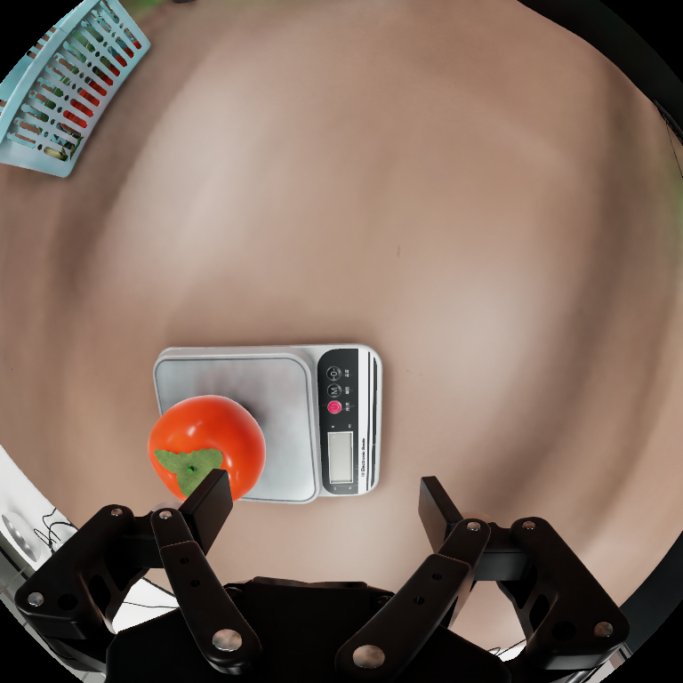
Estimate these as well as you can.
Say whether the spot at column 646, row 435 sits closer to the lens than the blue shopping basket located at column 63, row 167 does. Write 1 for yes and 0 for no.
0

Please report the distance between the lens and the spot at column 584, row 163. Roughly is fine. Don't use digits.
Nine inches

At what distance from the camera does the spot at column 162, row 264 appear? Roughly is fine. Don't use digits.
Ten inches

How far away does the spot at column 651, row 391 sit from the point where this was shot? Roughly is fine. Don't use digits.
Ten inches

